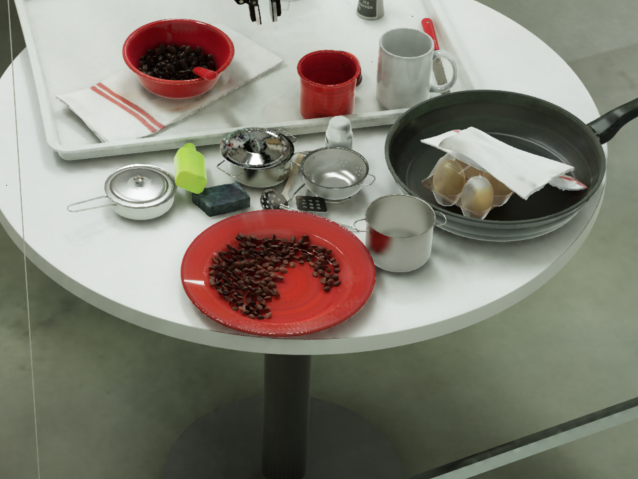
<question>Does the white towel at (525, 169) sit beyond the 1.9 metres mark from the camera?</question>
<answer>yes</answer>
<question>Would you say the small silver container at (338, 181) sits under 1 metre away from the camera?</question>
<answer>no</answer>
<question>What's the range from the camera to the red mug at (320, 86) (m)?</question>
<answer>The red mug at (320, 86) sits 3.22 metres from the camera.</answer>
